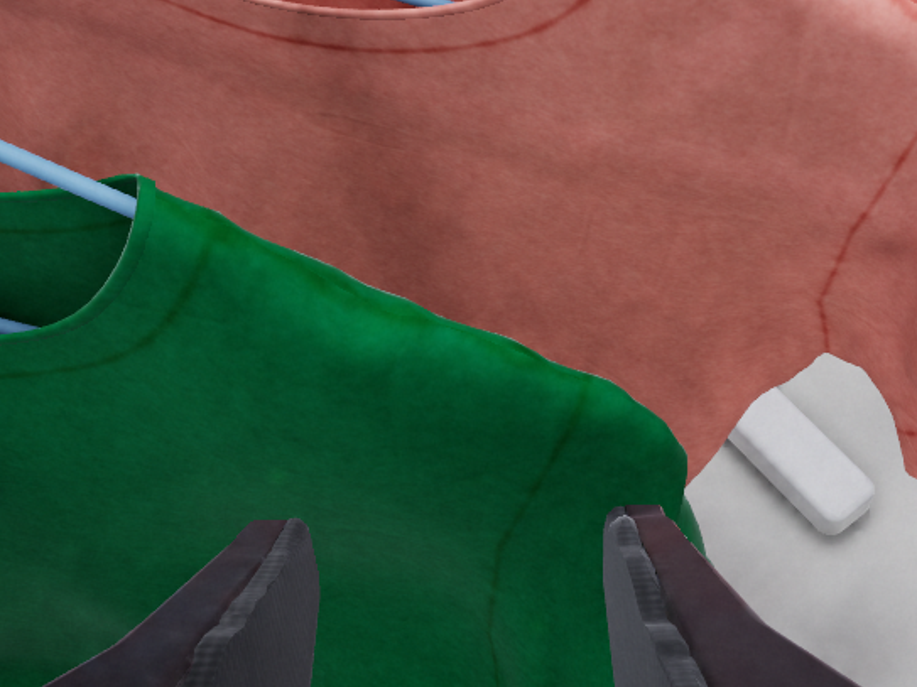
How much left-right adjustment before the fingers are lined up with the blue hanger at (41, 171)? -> left 3.2 in
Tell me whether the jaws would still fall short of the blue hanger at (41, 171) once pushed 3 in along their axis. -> yes
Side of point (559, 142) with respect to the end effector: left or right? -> right
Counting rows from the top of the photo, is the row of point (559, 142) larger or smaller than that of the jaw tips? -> smaller
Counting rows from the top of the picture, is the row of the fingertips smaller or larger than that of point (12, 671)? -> smaller
